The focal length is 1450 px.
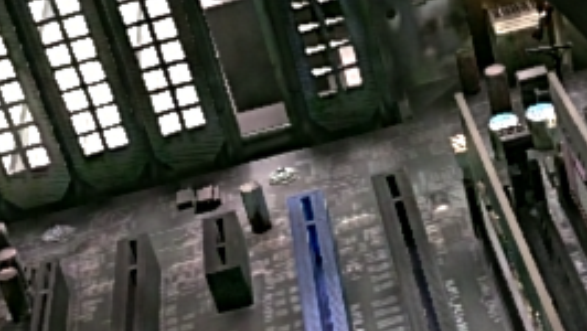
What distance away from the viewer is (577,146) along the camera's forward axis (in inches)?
11.38

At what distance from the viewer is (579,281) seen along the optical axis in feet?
0.937

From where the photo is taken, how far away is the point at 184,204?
36.5 centimetres

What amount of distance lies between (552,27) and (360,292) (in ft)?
0.376

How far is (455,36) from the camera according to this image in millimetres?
391

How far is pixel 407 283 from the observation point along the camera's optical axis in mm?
292

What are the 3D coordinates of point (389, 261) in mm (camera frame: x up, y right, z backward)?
(-21, 21, -321)

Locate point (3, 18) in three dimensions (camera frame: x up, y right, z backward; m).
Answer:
(0.035, -0.070, -0.357)

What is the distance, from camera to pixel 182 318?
1.057 feet

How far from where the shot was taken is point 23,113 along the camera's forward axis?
0.509 meters

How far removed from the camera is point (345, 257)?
328mm

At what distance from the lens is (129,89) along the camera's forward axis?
1.212 ft

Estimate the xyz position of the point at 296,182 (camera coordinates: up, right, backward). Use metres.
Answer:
(-0.004, 0.001, -0.364)
